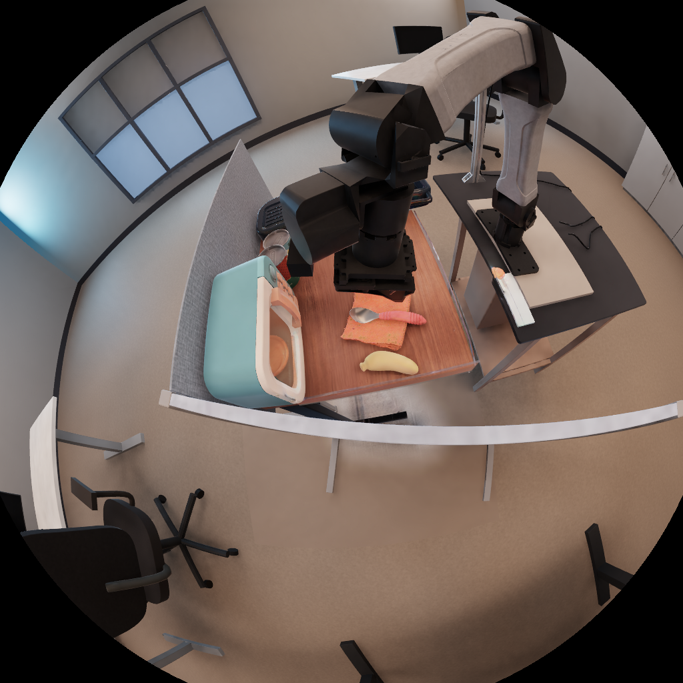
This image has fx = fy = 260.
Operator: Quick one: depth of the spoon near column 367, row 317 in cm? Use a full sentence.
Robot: The spoon near column 367, row 317 is at a depth of 46.0 cm.
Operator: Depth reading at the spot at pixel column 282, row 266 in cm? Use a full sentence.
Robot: The range from the camera to the spot at pixel column 282, row 266 is 47.5 cm.
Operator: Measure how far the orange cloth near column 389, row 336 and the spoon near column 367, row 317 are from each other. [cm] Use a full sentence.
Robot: The distance separating the orange cloth near column 389, row 336 and the spoon near column 367, row 317 is roughly 5.6 cm.
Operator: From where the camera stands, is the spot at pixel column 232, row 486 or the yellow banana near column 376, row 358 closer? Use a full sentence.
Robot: Weighing the spot at pixel column 232, row 486 against the yellow banana near column 376, row 358 for camera distance, the nearer is the yellow banana near column 376, row 358.
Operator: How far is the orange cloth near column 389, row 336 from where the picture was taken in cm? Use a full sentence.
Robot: The photo places the orange cloth near column 389, row 336 at a depth of 43.5 cm.
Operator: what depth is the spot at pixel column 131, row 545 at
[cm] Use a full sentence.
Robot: The estimated depth of the spot at pixel column 131, row 545 from the camera is 49.7 cm.
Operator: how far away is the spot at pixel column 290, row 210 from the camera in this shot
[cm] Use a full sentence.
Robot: As far as I can tell, the spot at pixel column 290, row 210 is 17.8 cm from the camera.
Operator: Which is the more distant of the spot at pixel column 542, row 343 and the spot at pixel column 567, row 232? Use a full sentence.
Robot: Ranking the spot at pixel column 542, row 343 and the spot at pixel column 567, row 232 by depth, the farther comes out as the spot at pixel column 542, row 343.
